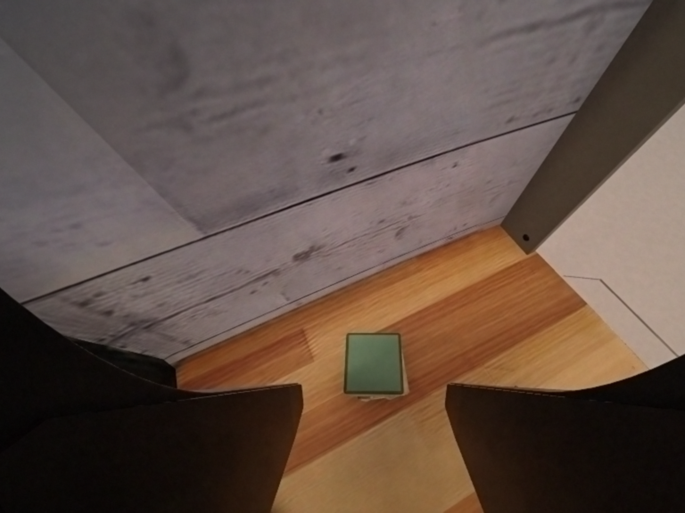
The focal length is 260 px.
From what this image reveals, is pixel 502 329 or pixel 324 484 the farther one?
pixel 502 329

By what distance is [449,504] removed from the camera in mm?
159

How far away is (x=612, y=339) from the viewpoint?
191 mm

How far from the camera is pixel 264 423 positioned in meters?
0.072

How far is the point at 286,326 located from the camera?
0.234 metres

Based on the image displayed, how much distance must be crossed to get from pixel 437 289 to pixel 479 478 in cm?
17.2

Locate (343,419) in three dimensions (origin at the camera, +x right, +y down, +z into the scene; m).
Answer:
(0.005, 0.122, 0.192)

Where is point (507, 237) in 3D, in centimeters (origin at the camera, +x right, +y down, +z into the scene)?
(17.3, -1.6, 25.1)

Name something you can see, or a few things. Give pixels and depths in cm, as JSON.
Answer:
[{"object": "green block", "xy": [367, 377], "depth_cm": 12.8}]

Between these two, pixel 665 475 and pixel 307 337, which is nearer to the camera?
pixel 665 475

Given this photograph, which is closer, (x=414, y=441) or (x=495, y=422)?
(x=495, y=422)

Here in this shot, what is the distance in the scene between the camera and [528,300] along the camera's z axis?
0.709 ft

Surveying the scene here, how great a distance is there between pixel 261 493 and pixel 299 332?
159 millimetres

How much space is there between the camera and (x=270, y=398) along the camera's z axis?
7.5cm

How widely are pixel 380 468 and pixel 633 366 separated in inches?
8.25

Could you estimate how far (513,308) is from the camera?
215 millimetres

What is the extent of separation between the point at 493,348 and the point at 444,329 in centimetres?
4.1

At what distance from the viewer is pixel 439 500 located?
16.1 cm
